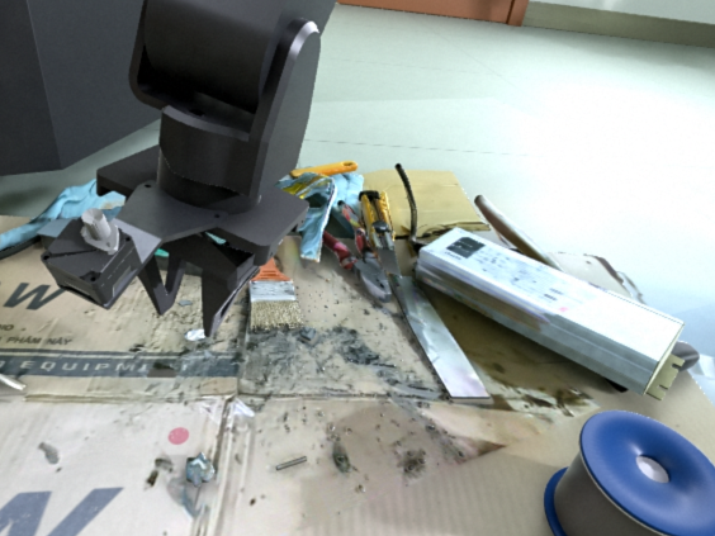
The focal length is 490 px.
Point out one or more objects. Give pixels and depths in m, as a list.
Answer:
- white electronic box (531, 304): 0.409 m
- orange handled paint brush (278, 311): 0.415 m
- yellow box cutter (380, 232): 0.493 m
- hammer (530, 245): 0.540 m

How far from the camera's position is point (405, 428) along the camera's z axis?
0.345 m

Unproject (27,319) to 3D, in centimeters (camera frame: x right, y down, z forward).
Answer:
(-25.7, 4.0, 37.4)

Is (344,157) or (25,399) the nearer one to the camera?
(25,399)

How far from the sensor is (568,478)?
11.79 inches

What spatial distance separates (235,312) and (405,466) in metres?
0.188

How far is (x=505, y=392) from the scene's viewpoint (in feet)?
1.271

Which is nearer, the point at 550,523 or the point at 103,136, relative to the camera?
the point at 550,523

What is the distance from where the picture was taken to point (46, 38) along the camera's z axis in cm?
44.7

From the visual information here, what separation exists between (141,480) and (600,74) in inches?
69.34

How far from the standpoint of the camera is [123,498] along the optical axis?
27.6 cm

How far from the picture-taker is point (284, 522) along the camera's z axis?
0.280m

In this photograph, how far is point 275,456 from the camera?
12.29 inches

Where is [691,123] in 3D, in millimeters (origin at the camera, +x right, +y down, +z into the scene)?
(804, -350, 1214)

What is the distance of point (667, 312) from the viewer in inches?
20.74

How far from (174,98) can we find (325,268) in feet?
0.903

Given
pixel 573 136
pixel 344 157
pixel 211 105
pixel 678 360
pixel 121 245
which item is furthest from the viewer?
pixel 573 136

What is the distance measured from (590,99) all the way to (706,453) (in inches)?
44.64
